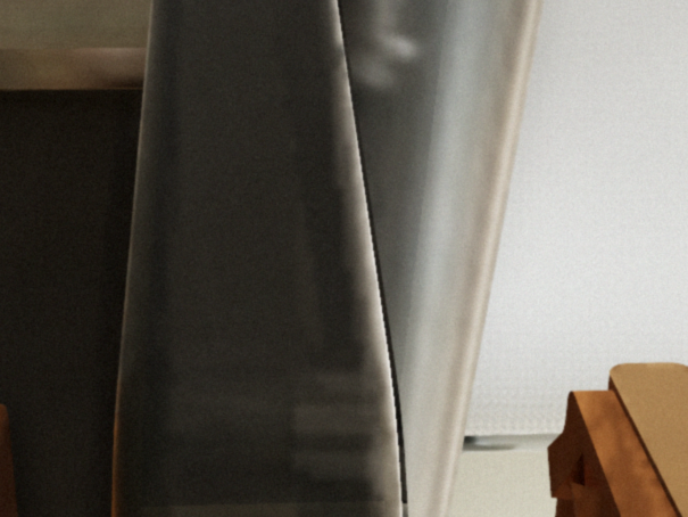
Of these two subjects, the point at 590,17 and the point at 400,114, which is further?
the point at 590,17

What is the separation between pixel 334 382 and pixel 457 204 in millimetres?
143

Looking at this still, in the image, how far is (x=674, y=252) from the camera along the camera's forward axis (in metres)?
0.26

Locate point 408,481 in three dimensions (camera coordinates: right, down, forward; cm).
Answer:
(1.1, 3.7, 22.9)

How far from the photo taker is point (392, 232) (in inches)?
7.14

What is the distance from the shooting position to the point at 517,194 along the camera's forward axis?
0.805ft

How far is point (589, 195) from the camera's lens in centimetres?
24.7

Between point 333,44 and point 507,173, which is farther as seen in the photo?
point 507,173

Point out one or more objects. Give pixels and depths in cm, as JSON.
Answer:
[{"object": "dark rectangular slab", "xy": [266, 203], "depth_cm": 4.7}]

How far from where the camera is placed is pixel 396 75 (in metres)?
0.16

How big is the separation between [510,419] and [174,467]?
0.868 ft

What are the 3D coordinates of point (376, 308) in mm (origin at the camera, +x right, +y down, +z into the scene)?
(1, 2, 43)

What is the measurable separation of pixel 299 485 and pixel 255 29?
0.02 meters

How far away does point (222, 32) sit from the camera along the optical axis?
0.06 metres

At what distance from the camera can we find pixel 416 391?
0.691 ft

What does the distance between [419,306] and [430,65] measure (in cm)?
4.5

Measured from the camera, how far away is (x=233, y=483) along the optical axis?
0.127 feet

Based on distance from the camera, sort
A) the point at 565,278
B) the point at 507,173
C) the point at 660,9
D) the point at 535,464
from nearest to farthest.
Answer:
1. the point at 507,173
2. the point at 660,9
3. the point at 565,278
4. the point at 535,464
